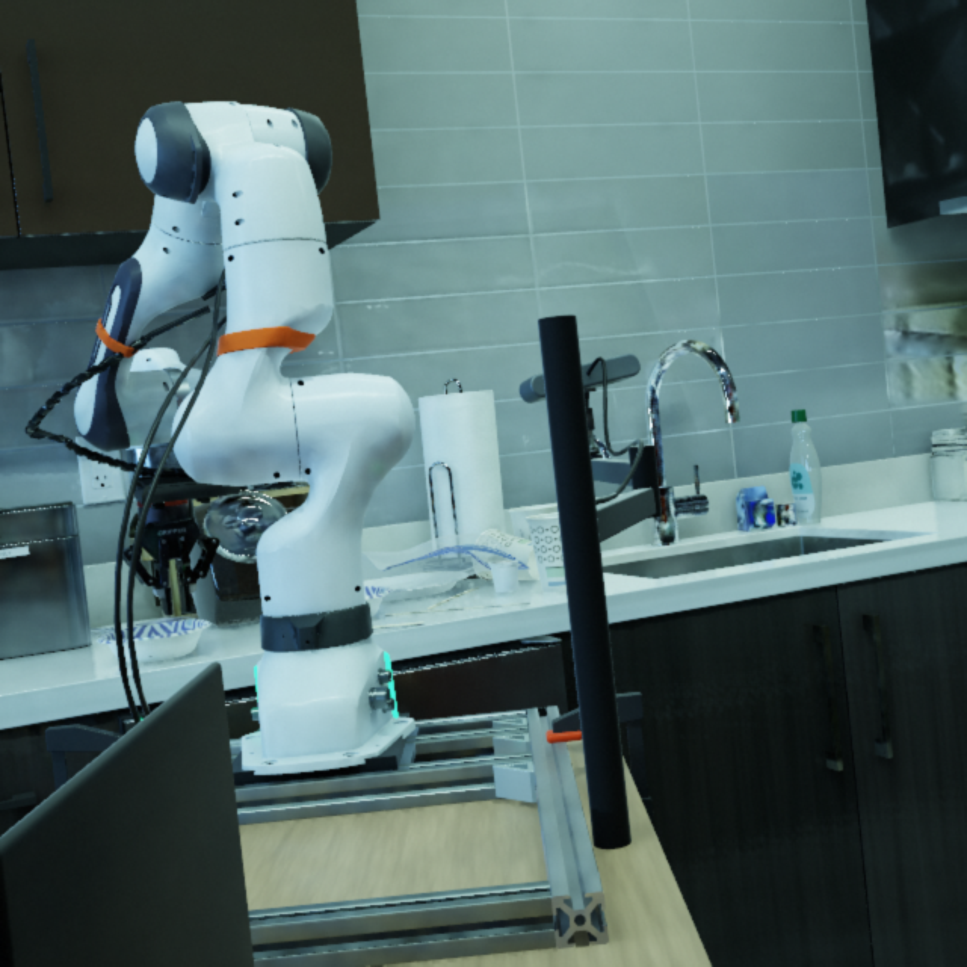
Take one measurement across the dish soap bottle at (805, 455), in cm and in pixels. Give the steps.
Real size ≈ 22.9 cm
Endpoints: (805, 409), (805, 524)
Size in pixels = 524 − 409 = 115 px
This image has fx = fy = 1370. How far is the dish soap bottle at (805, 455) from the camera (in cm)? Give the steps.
Distance from the camera = focal length × real size / size in pixels = 1370 × 22.9 / 115 = 272.8 cm
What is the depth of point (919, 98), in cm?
279.4
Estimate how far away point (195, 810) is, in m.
0.667
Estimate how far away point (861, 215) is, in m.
2.919
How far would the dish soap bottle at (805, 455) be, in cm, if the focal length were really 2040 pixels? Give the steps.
Distance from the camera = focal length × real size / size in pixels = 2040 × 22.9 / 115 = 406.2 cm
